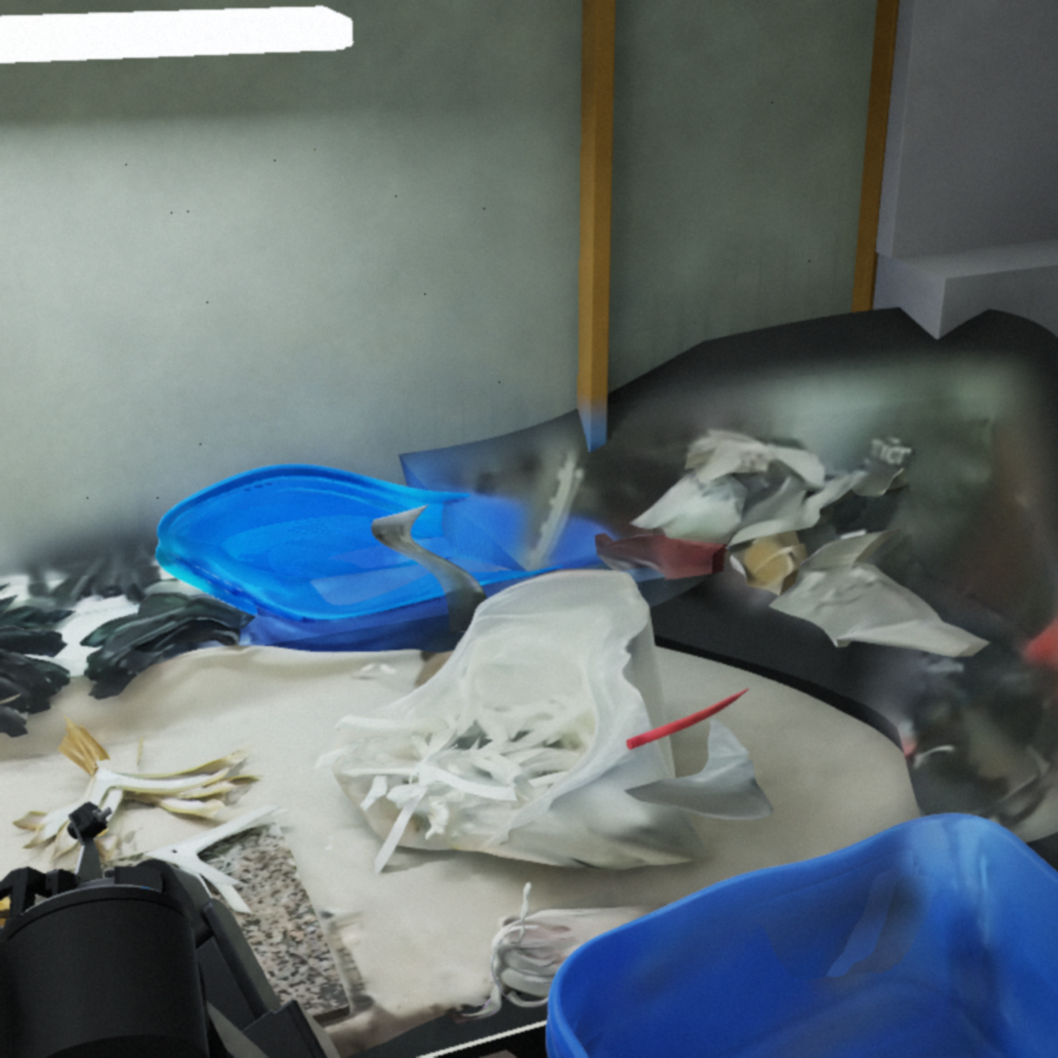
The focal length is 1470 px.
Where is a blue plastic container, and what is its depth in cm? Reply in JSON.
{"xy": [239, 540], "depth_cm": 218.5}
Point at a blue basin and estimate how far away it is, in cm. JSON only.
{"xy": [722, 989], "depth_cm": 156.9}
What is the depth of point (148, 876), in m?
1.35
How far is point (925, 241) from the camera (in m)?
2.36
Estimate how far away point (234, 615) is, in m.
2.07
